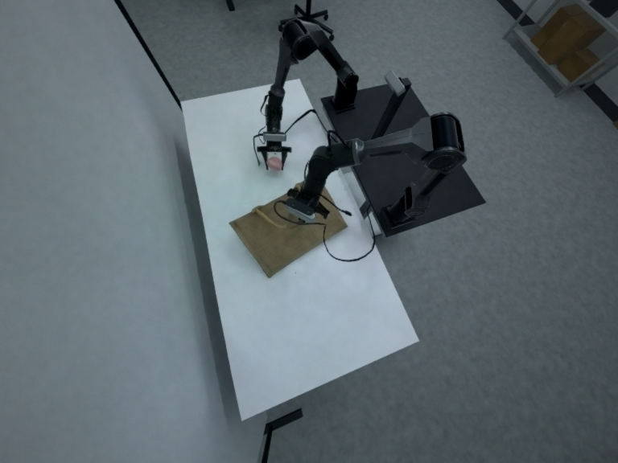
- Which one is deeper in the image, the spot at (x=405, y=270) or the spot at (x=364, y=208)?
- That would be the spot at (x=405, y=270).
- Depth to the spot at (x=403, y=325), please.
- About 77.4 centimetres from the camera.
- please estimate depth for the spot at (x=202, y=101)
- That's 103.6 centimetres.
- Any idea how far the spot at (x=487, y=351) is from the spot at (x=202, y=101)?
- Looks like 239.2 centimetres.
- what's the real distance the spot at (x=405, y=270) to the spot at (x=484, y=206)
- That's roughly 98.2 centimetres.
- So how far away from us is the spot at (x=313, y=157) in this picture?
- About 48.1 centimetres from the camera.
